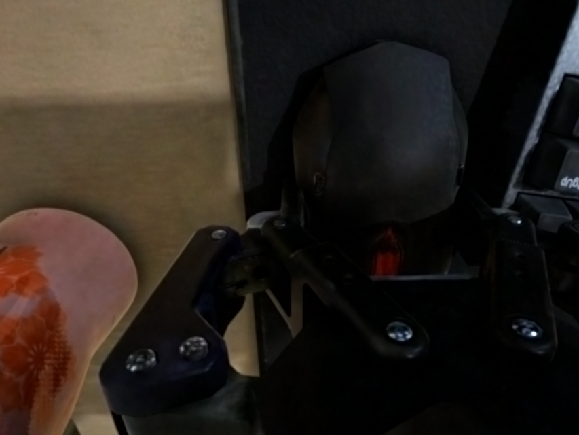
Estimate the true distance between the point at [33, 135] and the point at [164, 387].
[A] 0.512 m
[B] 0.141 m
[C] 0.269 m

B

Estimate the true distance between the point at [507, 246] and the point at [47, 45].
[A] 0.709 m
[B] 0.349 m
[C] 0.085 m
[D] 0.172 m

D

Estimate the true distance between the point at [354, 419] and the point at [80, 289].
[A] 0.027 m
[B] 0.057 m
[C] 0.121 m

C

